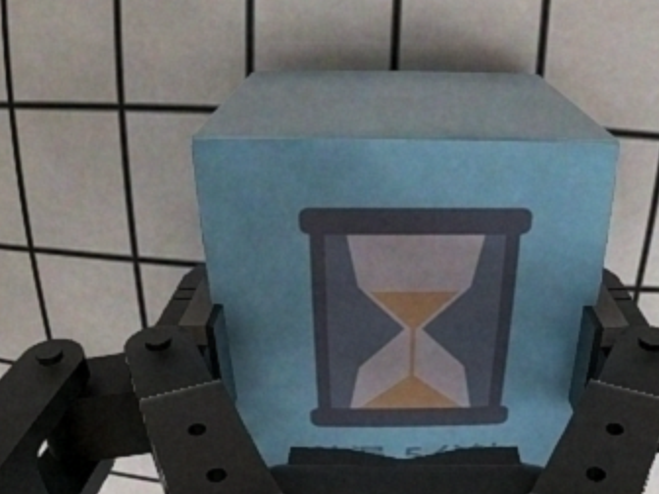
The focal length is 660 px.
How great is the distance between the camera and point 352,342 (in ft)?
0.41

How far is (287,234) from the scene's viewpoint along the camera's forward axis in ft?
0.38

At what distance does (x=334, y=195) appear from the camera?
4.36 inches

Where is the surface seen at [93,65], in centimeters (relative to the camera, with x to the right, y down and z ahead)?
(-6.8, -5.0, 17.6)

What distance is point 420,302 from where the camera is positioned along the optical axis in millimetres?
118

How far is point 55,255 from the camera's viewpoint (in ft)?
0.67

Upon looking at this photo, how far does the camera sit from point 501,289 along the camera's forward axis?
0.12m

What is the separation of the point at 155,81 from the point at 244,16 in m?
0.03

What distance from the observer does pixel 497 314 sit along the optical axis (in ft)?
0.39

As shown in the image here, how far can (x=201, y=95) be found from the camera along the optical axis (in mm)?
176

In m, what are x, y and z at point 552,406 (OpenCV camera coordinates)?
(0.044, 0.033, 0.126)

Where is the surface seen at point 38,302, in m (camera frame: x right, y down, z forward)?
(-0.100, 0.020, 0.213)

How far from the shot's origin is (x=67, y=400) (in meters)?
0.10
